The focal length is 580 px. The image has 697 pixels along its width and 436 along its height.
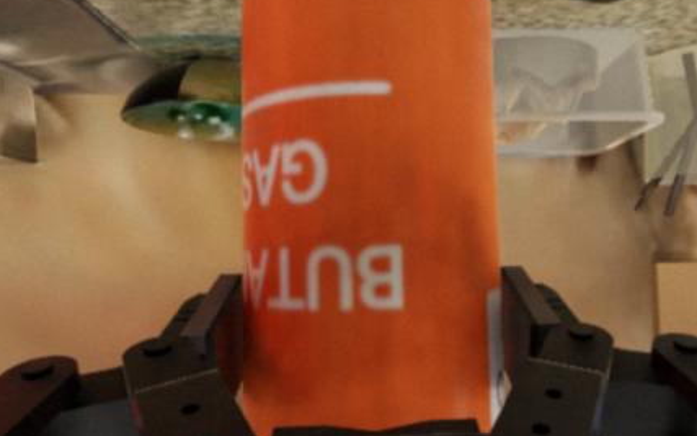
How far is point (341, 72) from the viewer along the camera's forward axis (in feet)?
0.395

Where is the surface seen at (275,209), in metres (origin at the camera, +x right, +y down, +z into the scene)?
(-0.015, -0.002, 0.126)

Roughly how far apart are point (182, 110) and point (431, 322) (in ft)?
1.516

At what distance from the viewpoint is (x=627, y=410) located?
103mm

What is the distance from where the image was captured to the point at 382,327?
11.6 centimetres

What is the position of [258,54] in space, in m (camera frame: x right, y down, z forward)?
(-0.019, -0.036, 0.132)

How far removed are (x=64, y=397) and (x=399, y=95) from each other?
0.081 m

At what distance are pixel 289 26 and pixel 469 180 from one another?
50mm

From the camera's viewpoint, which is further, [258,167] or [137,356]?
[258,167]

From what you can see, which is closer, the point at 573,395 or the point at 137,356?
the point at 573,395

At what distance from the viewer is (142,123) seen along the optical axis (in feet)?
1.677

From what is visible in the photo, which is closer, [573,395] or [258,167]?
[573,395]

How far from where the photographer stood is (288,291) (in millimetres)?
123

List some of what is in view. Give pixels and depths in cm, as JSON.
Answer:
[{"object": "green bowl", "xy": [183, 98], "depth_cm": 42.3}]

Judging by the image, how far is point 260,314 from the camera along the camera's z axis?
0.129 m

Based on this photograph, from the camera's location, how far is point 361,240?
11.8cm

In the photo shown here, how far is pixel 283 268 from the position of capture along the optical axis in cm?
12.4
